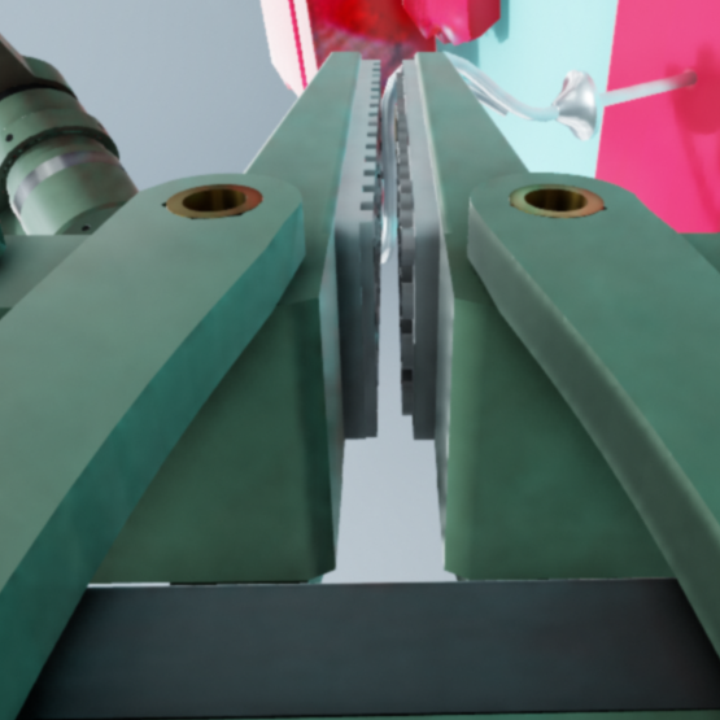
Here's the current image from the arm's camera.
What depth does the camera see the spot at x=703, y=548 at?
[a] 68 mm [b] 41 mm [c] 113 mm [d] 24 mm
Answer:
d
How far are the spot at x=446, y=147 and the spot at x=206, y=286 from each other?
[a] 22 mm [b] 11 mm [c] 41 mm [d] 78 mm
Answer:
c
How far does the spot at x=358, y=87 lie from the point of view of this shot?
[a] 98 mm [b] 49 mm [c] 69 mm
Answer:
a
The spot at x=625, y=149 and the spot at x=340, y=112: which is further from the camera?
[a] the spot at x=625, y=149 [b] the spot at x=340, y=112
Answer:
a
Distance, the spot at x=703, y=548 to the spot at x=625, y=149?
[a] 153 mm [b] 71 mm
Answer:
a
The spot at x=230, y=413 is how far from the camera?
[a] 35 mm [b] 50 mm
Answer:
b
For this image, determine the depth of the spot at x=446, y=147.
[a] 33 mm [b] 72 mm
Answer:
b
